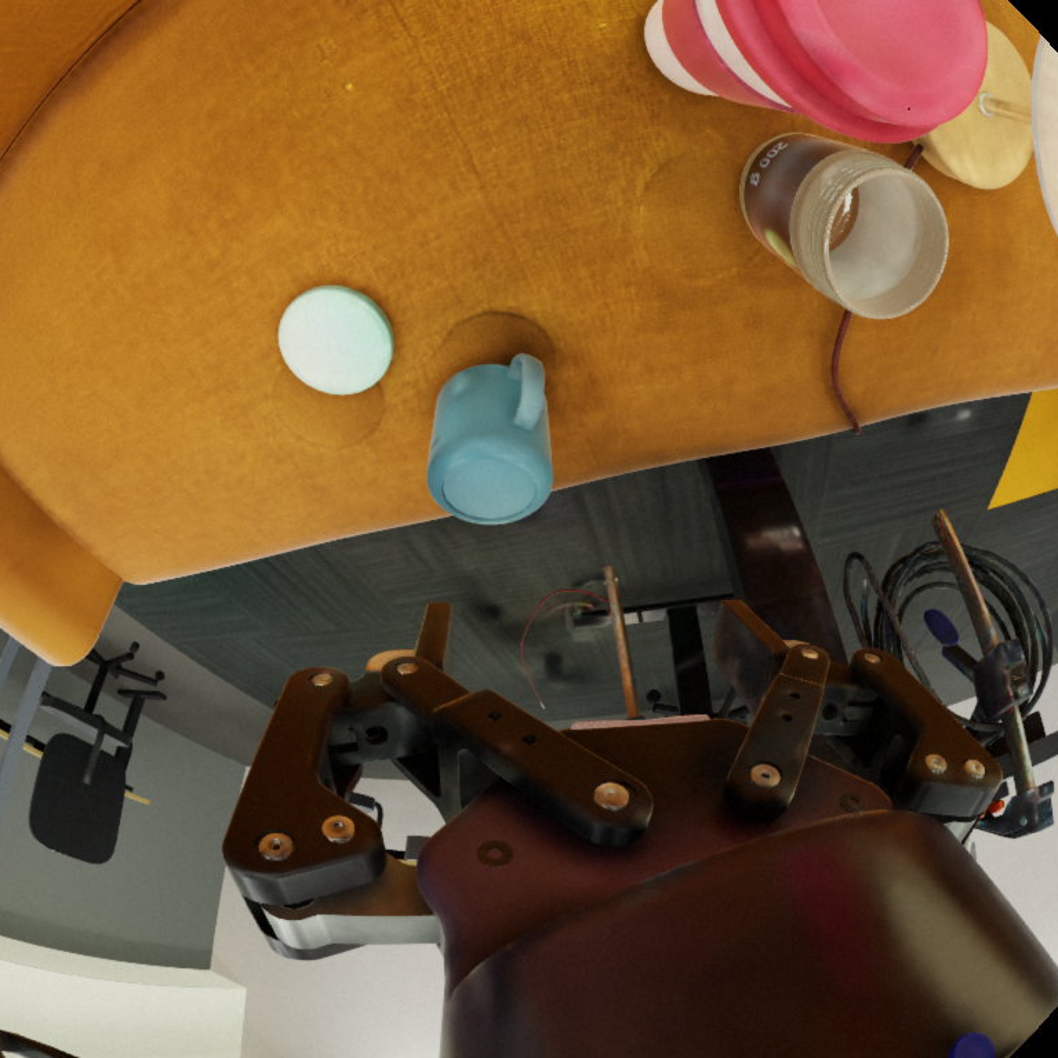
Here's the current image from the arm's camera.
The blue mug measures 79 mm across.
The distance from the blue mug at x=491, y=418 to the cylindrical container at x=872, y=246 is 265 mm.
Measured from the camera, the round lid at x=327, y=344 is 328 mm away.
